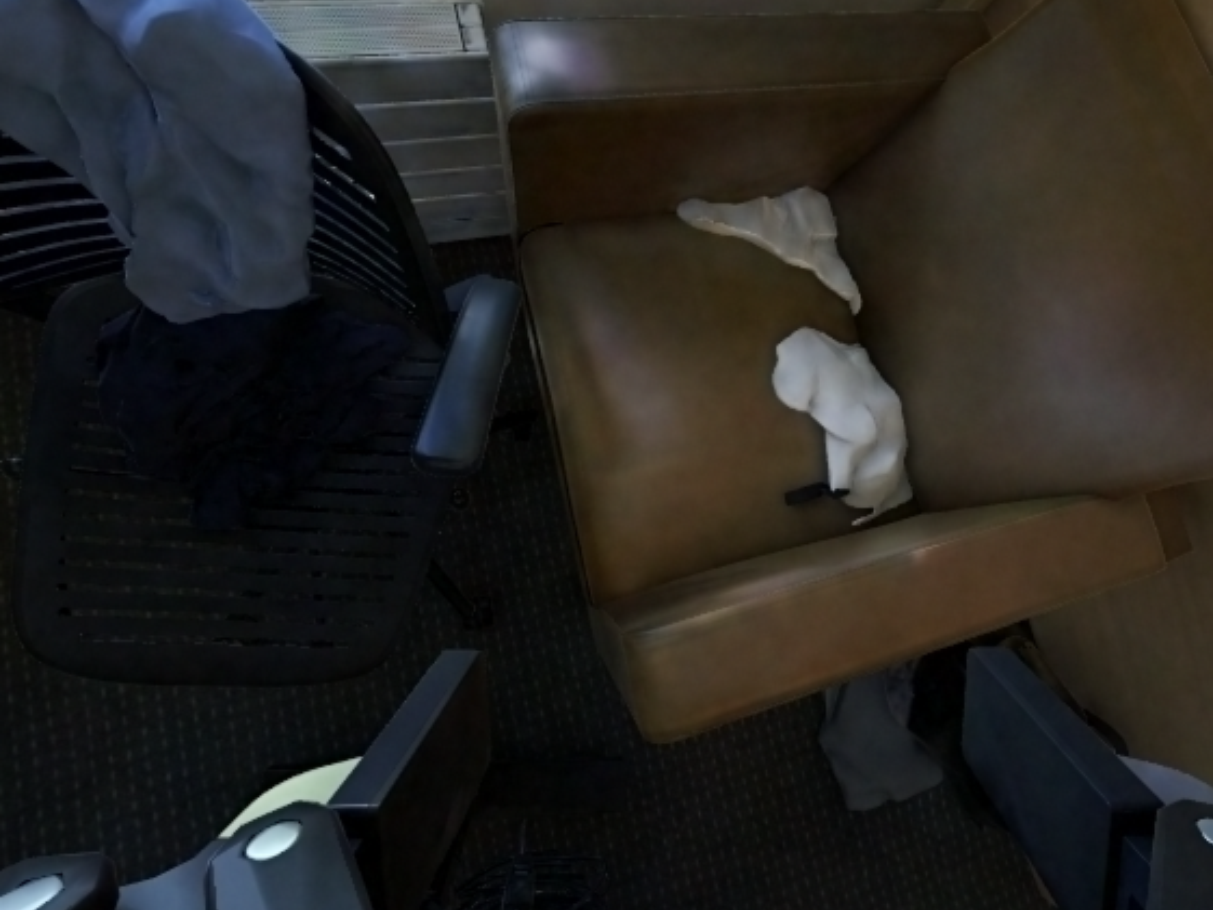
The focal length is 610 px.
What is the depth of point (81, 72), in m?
0.400
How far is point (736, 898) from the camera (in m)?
1.174
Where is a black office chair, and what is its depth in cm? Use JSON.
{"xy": [392, 251], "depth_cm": 52.5}
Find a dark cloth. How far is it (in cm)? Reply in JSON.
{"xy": [256, 409], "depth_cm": 71.1}
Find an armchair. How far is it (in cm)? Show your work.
Location: (1038, 297)
Endpoints: (794, 13), (1008, 624)
Size in pixels = sqrt((1008 - 794)^2 + (624 - 13)^2) = 647 px
True size: about 76.9 cm
Depth = focal length * true size / size in pixels = 610 * 76.9 / 647 = 72.5 cm
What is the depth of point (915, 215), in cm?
83.9
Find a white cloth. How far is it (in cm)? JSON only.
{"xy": [781, 228], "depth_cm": 96.1}
